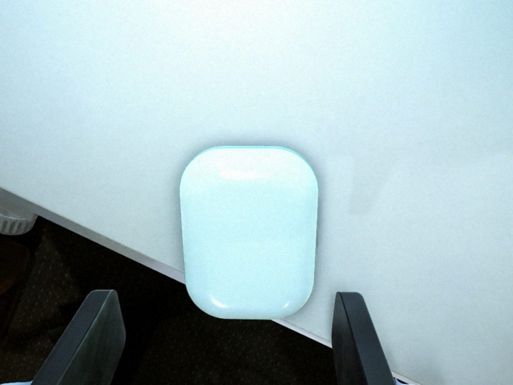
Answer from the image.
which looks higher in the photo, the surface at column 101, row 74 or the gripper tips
the surface at column 101, row 74
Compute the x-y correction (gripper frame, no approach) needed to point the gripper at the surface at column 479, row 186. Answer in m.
right by 0.088 metres, up by 0.026 metres
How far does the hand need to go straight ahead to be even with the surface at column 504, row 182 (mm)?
30 millimetres
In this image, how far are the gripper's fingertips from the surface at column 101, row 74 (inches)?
3.4 inches
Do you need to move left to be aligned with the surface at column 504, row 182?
no
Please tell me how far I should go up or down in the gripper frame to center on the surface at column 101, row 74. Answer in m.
up by 0.063 metres
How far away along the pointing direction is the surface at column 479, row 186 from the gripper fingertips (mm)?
30 millimetres
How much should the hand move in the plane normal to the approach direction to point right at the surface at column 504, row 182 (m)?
right by 0.097 metres, up by 0.027 metres
